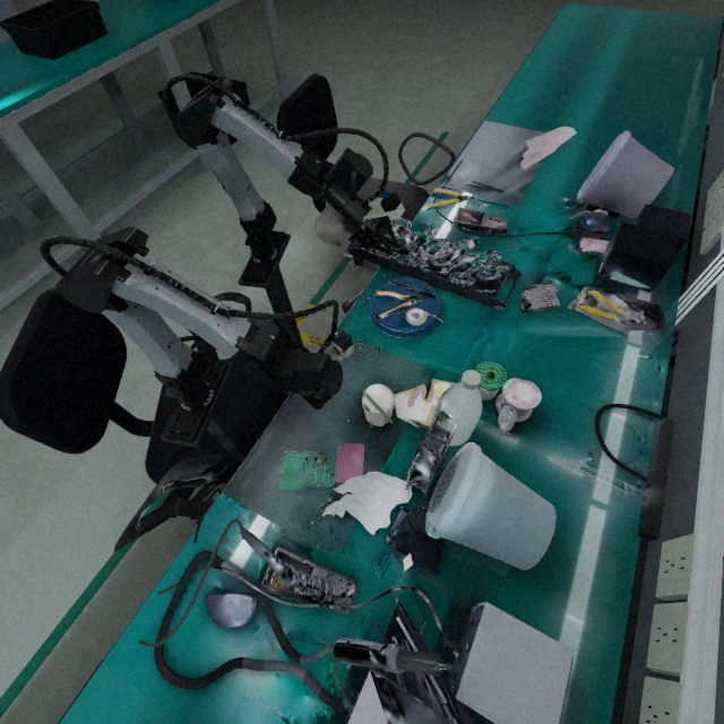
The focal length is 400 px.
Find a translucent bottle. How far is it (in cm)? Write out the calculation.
Location: (470, 411)
Opposite edges: (436, 407), (477, 421)
Size in pixels = √((477 - 436)² + (421 - 407)²) = 43 px
Physical size ≈ 7.7 cm
Depth = focal length · physical size / size in pixels = 400 · 7.7 / 43 = 71.6 cm
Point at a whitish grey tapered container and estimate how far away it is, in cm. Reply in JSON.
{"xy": [468, 501], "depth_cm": 60.1}
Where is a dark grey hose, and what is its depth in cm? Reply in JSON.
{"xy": [309, 678], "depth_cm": 59.7}
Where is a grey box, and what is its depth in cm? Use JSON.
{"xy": [525, 679], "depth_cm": 53.2}
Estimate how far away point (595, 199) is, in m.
1.127
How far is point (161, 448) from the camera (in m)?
1.223
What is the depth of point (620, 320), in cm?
96.3
